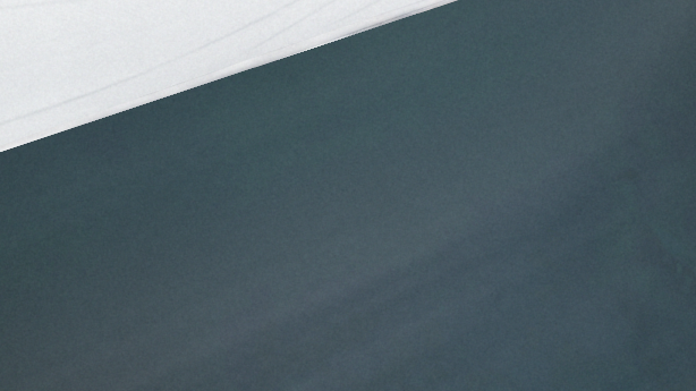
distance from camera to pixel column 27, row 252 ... 41.2 centimetres.
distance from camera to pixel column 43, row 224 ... 42.4 centimetres.
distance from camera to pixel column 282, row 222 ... 43.2 centimetres.
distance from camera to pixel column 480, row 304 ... 40.6 centimetres.
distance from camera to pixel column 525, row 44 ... 53.3 centimetres.
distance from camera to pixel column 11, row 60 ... 44.7 centimetres.
